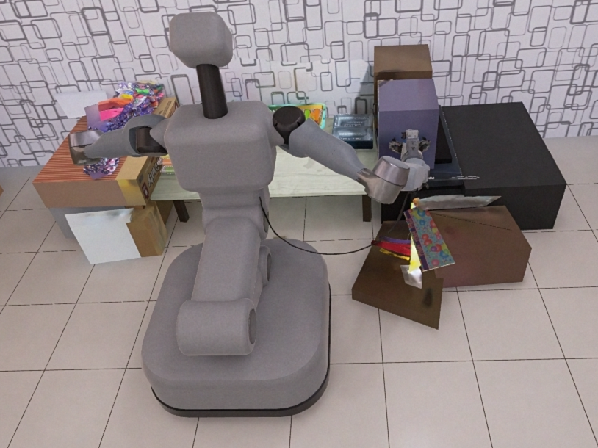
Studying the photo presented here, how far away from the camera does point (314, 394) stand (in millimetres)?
1573

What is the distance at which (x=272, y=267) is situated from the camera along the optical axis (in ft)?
5.727

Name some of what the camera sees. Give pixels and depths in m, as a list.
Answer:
- cardboard box (74, 190): 2.115 m
- colourful printed card (433, 255): 1.807 m
- brown carton (480, 260): 1.821 m

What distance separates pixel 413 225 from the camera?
76.44 inches

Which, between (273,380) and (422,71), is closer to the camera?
(273,380)

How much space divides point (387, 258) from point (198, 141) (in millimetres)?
907

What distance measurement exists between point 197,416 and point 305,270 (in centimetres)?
57.0

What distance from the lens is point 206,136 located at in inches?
56.88

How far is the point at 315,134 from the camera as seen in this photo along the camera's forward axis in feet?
4.732

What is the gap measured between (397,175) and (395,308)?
681 mm

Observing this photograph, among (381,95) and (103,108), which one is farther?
(103,108)

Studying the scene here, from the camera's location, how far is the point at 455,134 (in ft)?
7.367

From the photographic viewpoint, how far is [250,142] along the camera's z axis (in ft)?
4.728

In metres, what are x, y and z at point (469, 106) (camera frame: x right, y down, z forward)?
(0.818, -0.561, 2.402)

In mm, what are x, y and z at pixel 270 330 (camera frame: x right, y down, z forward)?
(-86, 325, 1554)

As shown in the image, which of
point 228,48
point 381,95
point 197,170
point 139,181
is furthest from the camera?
point 139,181

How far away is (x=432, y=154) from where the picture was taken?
1.976m

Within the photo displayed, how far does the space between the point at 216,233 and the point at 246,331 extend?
1.175 ft
